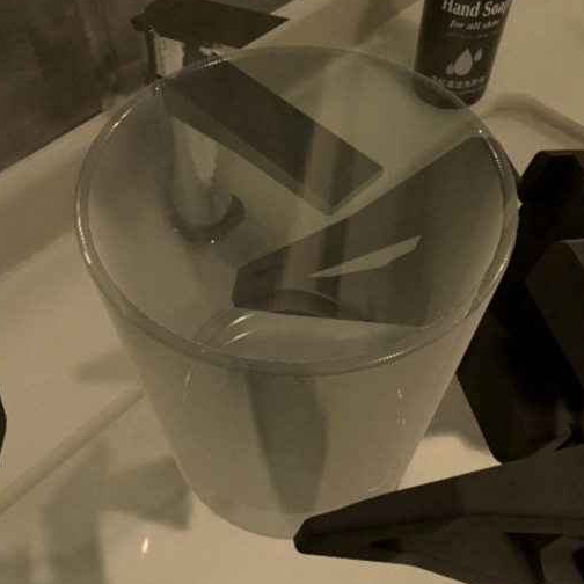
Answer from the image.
Operator: distance camera the point at <139, 407>
Answer in mm.
Robot: Maybe 459 mm.
Operator: distance camera the clear tumbler @ <275, 187>
Answer in mm.
Robot: Maybe 151 mm.
Operator: distance camera the tap lever @ <201, 13>
Answer in mm.
Robot: Maybe 333 mm.
Operator: distance camera the black soap pump bottle @ <453, 44>
Answer in mm.
Robot: Maybe 485 mm.
Operator: distance camera the point at <140, 37>
Answer in mm.
Robot: Maybe 429 mm.
Operator: distance camera the point at <28, 494>
Answer in mm.
Robot: Maybe 422 mm.
